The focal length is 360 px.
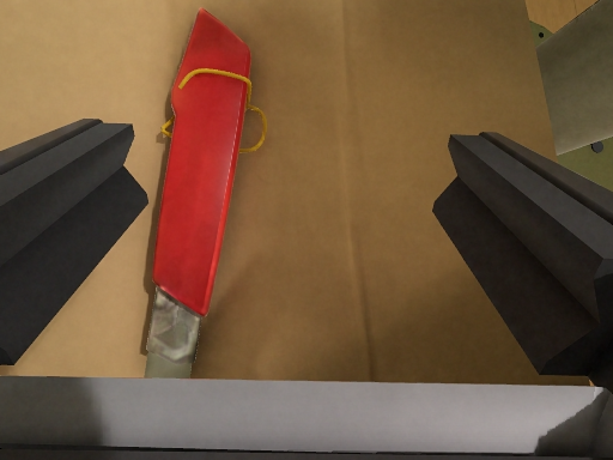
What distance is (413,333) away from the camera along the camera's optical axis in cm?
17.6

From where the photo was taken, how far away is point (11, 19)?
0.151 metres

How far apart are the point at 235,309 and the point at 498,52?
19.7cm

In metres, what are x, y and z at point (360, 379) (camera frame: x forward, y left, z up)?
(0.170, -0.026, -0.070)

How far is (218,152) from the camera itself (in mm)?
153

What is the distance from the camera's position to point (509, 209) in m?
0.065

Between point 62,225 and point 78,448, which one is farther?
point 62,225

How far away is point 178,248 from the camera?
0.147 meters

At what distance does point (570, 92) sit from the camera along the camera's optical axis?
1.403ft

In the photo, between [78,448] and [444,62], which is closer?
[78,448]

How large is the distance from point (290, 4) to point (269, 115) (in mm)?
59

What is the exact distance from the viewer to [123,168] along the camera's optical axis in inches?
3.66

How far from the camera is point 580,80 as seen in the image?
1.353ft

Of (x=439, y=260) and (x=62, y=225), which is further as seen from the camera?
(x=439, y=260)

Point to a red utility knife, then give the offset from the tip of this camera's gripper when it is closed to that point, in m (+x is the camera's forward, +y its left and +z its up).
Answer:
[216, 53], offset (0.050, 0.035, 0.054)

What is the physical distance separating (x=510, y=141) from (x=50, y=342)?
0.179 metres

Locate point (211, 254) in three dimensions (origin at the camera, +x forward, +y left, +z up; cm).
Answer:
(14.9, 3.9, -1.0)

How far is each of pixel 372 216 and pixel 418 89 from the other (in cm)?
7.3
